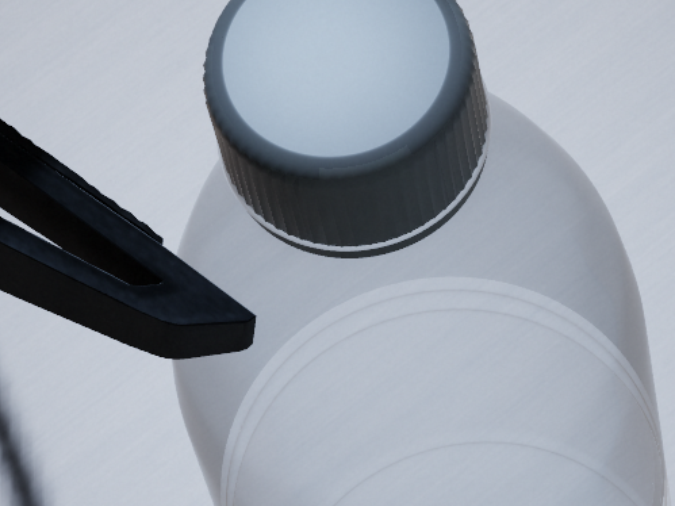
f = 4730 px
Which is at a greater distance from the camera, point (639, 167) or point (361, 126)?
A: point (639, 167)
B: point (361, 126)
A: point (639, 167)
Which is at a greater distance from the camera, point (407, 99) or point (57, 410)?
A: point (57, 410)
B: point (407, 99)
A: point (57, 410)
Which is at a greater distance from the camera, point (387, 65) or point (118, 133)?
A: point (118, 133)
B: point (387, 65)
A: point (118, 133)
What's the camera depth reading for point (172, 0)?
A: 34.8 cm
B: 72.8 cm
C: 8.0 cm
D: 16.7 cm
B: 72.8 cm
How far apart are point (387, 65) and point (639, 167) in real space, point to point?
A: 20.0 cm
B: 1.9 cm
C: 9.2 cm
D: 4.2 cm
A: 20.0 cm
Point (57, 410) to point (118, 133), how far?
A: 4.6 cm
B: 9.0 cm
A: 4.6 cm
